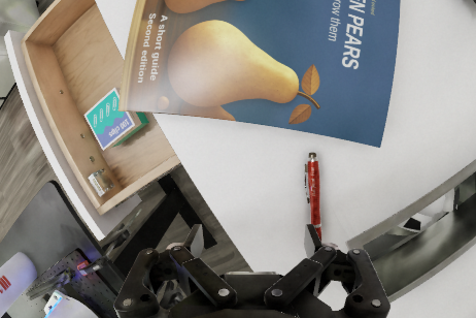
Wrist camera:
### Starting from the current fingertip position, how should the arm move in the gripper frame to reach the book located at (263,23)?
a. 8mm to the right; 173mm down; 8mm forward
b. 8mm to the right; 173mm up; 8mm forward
b.

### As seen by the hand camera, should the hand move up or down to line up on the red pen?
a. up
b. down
a.

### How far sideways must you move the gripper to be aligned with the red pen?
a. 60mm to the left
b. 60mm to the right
b.

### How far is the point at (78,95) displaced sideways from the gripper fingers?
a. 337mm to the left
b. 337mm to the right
a.

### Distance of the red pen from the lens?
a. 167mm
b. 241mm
b.

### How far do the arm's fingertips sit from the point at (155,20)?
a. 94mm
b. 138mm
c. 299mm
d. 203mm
d.

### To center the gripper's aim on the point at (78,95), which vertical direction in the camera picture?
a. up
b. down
a.

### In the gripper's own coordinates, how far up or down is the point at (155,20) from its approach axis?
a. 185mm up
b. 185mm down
a.

